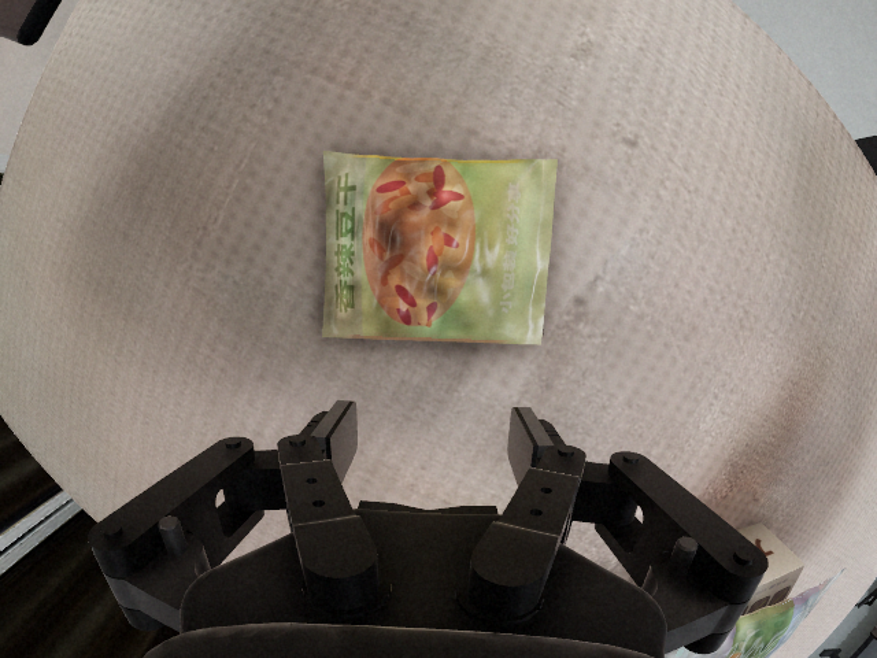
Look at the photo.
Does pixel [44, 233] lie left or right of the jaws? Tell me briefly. I'd say left.
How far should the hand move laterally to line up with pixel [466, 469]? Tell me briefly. Approximately 17 millimetres to the right.
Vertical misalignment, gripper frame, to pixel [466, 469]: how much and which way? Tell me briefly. Approximately 47 millimetres down.
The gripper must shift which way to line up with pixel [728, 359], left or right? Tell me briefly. I'm going with right.
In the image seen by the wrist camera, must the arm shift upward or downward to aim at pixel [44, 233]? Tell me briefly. I'd say up.
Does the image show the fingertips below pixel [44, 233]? Yes.
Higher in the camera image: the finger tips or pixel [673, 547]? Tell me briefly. The finger tips are higher in the camera image.
